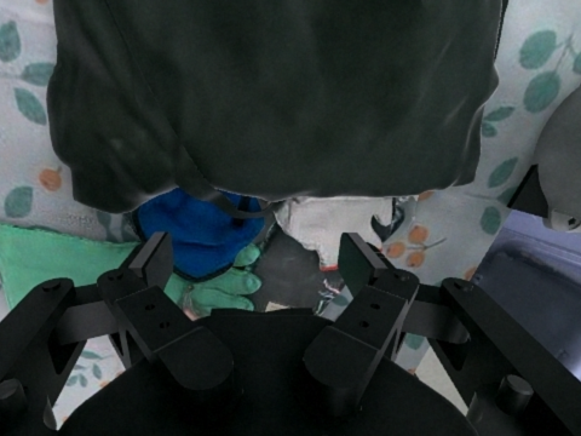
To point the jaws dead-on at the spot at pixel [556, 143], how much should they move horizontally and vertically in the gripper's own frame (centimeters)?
The sideways and vertical offset from the gripper's axis to the spot at pixel [556, 143] is 28.3 cm right and 3.6 cm up.
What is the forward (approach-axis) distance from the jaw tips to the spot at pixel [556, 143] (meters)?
Roughly 0.132 m.
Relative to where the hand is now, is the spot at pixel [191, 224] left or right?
My answer: left.
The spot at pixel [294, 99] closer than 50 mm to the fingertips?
No.
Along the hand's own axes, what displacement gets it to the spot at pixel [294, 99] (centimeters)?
It's 2.9 cm right, 7.3 cm up and 7.9 cm forward in the gripper's frame.
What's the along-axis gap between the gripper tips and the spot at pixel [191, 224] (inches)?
Roughly 5.2 in.
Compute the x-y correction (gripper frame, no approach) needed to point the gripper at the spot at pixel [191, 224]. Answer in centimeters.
The alignment correction needed for the spot at pixel [191, 224] in the tool frame is 6.2 cm left and 4.3 cm down.
